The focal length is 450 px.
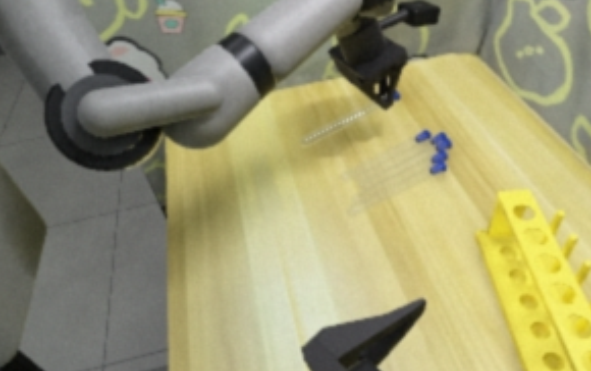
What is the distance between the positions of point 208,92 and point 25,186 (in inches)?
72.00

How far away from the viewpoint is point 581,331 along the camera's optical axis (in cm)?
45.4

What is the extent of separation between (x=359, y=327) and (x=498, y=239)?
0.35 meters

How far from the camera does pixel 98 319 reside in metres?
1.38

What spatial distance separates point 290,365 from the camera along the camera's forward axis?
47.6cm

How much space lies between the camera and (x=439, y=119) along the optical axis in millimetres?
729

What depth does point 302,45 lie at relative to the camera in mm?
397

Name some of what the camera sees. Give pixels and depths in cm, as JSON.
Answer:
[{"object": "yellow test tube rack", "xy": [516, 257], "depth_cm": 52.3}, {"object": "clear test tube", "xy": [304, 143], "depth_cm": 62.6}]

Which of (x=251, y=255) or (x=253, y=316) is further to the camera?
(x=251, y=255)

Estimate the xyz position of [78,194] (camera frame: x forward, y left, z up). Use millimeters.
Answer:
(1780, 865, -33)

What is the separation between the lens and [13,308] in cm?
39.0

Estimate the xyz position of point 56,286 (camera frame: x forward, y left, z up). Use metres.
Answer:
(1.484, 0.789, -0.329)

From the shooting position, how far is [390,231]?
58.3cm

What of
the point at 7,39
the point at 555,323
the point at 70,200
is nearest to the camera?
the point at 7,39

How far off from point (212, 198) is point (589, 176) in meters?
0.53

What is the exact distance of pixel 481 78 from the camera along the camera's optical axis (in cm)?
79.6

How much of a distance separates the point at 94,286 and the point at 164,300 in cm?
25.5

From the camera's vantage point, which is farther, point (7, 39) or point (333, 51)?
point (333, 51)
